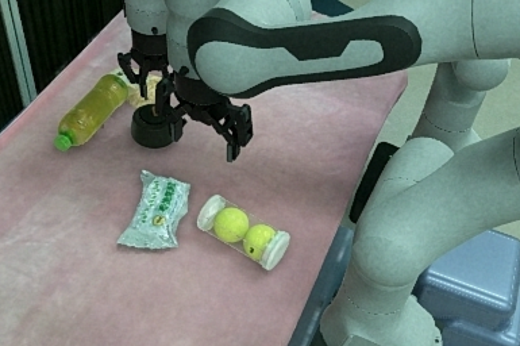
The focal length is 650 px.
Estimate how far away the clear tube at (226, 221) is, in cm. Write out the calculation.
True span ≈ 14.7 cm
Edges: (202, 207), (268, 246)
Span in pixels = √((268 − 202)² + (246 − 207)²) = 77 px
Depth = focal length × true span ÷ span in pixels = 650 × 14.7 ÷ 77 = 124.1 cm
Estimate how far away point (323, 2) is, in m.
2.58
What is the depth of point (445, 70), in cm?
129.7
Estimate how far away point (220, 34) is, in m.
0.67
